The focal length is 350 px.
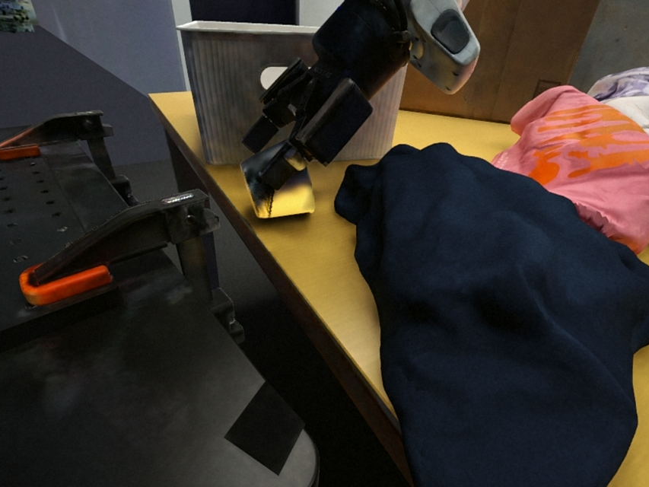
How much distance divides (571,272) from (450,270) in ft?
0.203

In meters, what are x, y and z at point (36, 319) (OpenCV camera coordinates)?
(-0.143, 0.038, 0.171)

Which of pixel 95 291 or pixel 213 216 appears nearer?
pixel 95 291

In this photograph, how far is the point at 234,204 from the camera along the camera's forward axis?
0.383 metres

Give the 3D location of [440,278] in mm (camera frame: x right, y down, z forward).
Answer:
(63, 19, 188)

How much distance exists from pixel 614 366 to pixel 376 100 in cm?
39.8

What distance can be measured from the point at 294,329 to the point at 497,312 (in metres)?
1.083

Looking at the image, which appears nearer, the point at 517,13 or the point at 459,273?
the point at 459,273

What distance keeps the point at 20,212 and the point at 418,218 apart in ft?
0.960

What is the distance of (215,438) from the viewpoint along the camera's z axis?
138 millimetres

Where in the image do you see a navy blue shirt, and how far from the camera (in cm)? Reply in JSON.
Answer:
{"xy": [514, 399], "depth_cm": 15.7}

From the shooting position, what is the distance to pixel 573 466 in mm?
139

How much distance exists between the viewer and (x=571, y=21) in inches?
23.94

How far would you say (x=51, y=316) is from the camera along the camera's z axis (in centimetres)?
17.5

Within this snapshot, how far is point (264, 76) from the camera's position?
748 mm

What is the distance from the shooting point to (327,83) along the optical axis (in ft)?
0.961

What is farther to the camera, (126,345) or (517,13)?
(517,13)

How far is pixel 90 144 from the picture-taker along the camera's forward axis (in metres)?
0.386
